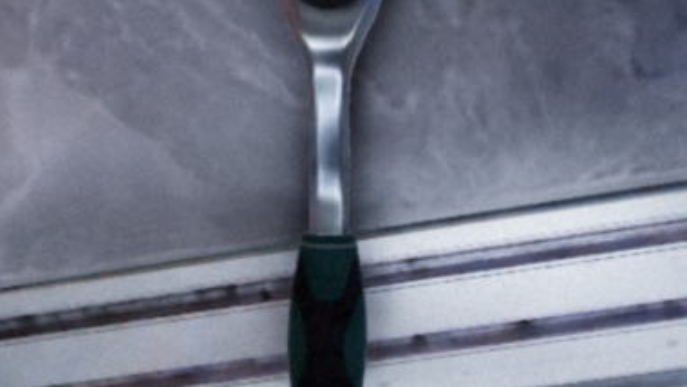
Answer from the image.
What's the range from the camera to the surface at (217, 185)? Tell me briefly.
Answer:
0.130 m.
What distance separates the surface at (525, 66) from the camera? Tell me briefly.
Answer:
0.118 m or so.
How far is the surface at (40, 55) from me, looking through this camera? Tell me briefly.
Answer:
Depth: 0.124 m.
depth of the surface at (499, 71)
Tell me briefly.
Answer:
0.119 m.
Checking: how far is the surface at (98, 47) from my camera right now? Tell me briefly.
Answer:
0.123 m or so.
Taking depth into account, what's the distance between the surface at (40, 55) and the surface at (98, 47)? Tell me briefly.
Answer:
approx 0.017 m
